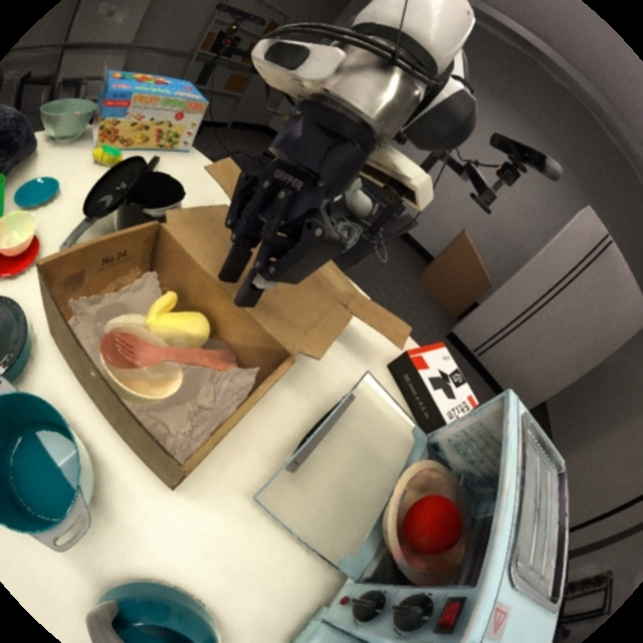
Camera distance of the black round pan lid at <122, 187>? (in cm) 31.0 cm.
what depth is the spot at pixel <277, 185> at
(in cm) 20.9 cm.
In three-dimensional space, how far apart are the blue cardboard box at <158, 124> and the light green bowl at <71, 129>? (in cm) 23.5 cm.
